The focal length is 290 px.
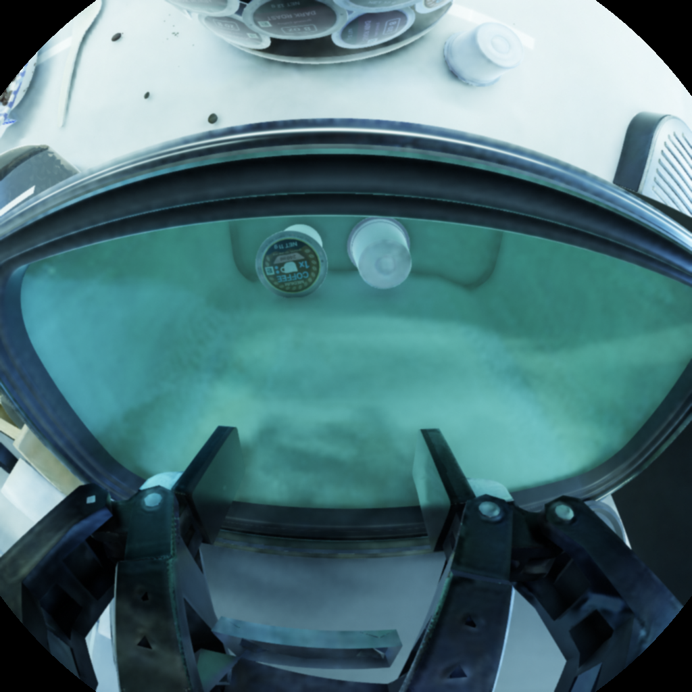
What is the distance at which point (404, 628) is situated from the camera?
6.9cm

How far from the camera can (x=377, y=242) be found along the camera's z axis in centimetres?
18.4

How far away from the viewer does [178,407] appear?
129mm

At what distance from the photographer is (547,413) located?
135 mm

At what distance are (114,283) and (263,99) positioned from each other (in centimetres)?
17.6

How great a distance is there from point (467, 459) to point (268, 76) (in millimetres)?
274

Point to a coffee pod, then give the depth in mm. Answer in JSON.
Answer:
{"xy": [301, 272], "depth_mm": 195}

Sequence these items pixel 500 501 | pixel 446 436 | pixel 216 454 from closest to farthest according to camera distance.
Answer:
pixel 500 501 < pixel 216 454 < pixel 446 436

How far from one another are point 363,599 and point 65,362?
0.131 metres

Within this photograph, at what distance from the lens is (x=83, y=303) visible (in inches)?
2.94

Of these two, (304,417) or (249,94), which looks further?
(249,94)

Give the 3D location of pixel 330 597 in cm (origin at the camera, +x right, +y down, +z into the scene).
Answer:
(-0.6, 8.9, 7.8)

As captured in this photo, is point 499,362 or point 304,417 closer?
point 304,417

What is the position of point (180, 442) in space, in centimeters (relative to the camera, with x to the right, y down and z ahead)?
(-7.7, 4.5, 11.7)

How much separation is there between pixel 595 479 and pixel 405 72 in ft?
0.918

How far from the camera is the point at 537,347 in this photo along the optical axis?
168mm

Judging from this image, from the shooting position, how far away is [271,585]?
0.079 m

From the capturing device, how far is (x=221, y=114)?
16.3 centimetres
